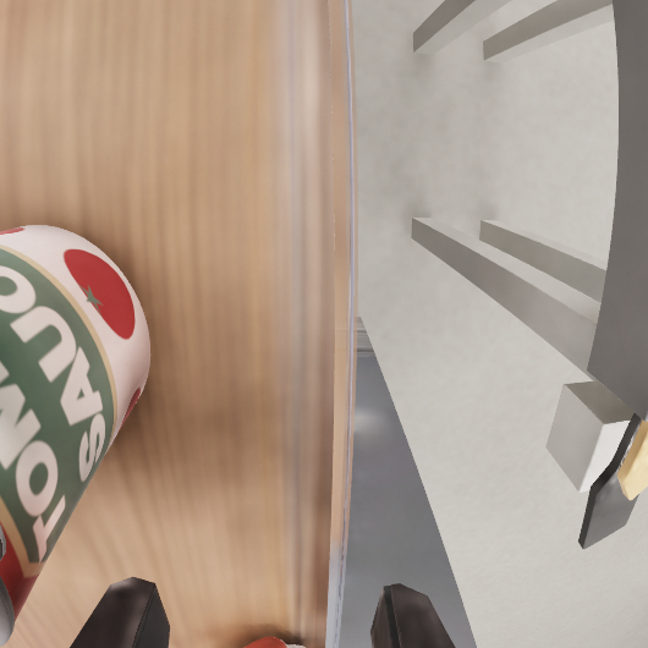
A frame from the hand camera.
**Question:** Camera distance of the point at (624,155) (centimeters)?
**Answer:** Somewhere near 12.6 centimeters.

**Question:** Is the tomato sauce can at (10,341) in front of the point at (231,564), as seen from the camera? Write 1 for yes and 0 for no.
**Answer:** 1

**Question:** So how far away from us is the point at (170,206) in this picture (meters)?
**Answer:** I'd estimate 0.094 meters.

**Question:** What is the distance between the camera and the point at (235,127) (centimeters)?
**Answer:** Roughly 8.9 centimeters from the viewpoint.

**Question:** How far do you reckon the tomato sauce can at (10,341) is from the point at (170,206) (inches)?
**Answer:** Roughly 2.0 inches in a straight line.

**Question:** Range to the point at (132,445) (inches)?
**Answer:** It's about 4.6 inches away.

